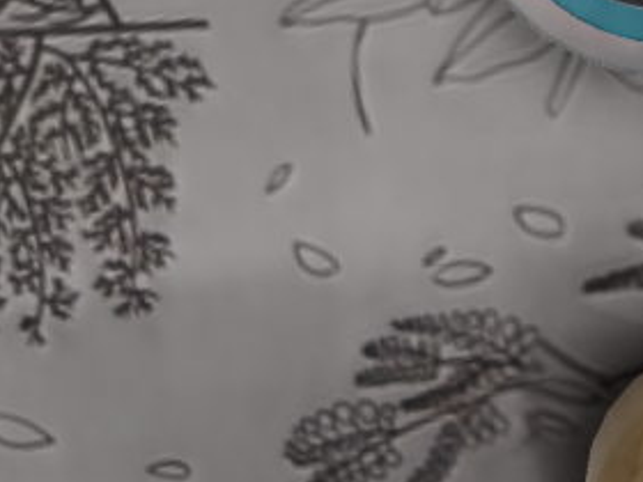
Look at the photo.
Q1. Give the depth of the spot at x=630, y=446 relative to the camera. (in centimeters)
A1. The spot at x=630, y=446 sits about 12.7 cm away.

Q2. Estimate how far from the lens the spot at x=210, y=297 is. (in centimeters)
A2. Roughly 15.0 cm.

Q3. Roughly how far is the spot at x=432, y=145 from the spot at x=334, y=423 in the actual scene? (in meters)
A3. 0.033 m

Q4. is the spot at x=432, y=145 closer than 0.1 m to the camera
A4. no

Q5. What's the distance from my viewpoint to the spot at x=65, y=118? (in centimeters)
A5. It's 14.9 cm away.

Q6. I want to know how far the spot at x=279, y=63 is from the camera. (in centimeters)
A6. 14.4 cm, roughly.

